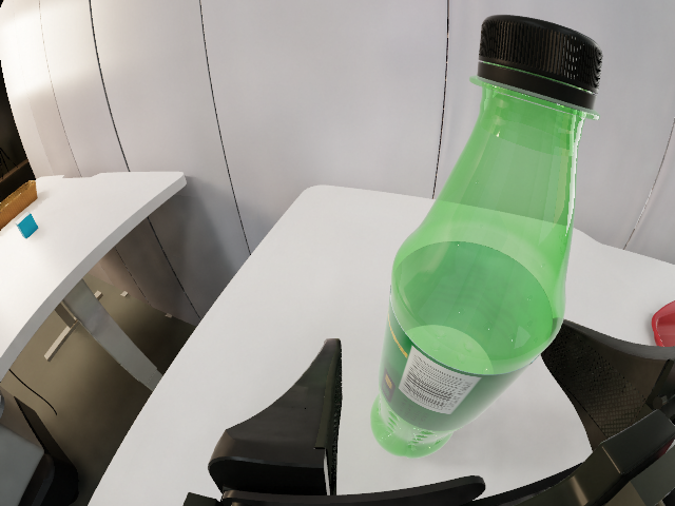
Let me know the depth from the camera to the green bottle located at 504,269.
It's 5.8 cm away.
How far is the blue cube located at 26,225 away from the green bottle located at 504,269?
My estimate is 90.4 cm.
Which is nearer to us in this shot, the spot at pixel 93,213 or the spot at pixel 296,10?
The spot at pixel 296,10 is nearer.
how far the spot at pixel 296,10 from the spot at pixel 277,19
That's roughly 3.4 cm.
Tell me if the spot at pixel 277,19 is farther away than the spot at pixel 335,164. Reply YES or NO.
NO
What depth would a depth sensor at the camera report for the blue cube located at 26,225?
42.8 cm or so.
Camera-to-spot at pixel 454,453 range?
About 17.2 cm from the camera.
